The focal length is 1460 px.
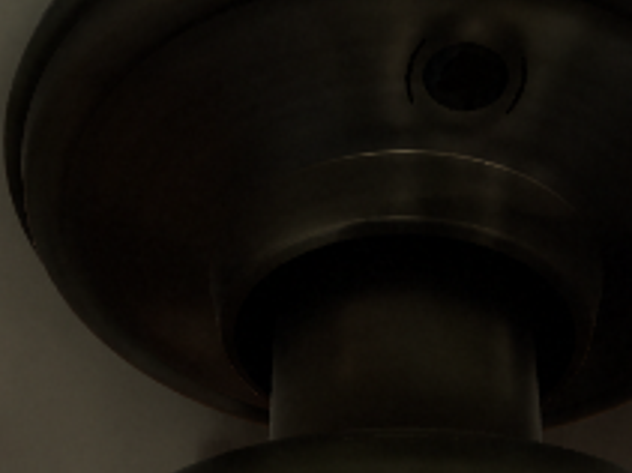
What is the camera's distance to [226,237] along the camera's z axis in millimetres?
115

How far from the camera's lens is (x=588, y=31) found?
10.5 cm

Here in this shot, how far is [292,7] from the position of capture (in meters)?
0.104

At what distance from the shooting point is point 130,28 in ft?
0.350

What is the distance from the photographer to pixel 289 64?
0.350 ft

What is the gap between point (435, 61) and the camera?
10.5 cm

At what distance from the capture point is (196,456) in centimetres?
16.6

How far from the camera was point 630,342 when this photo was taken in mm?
129
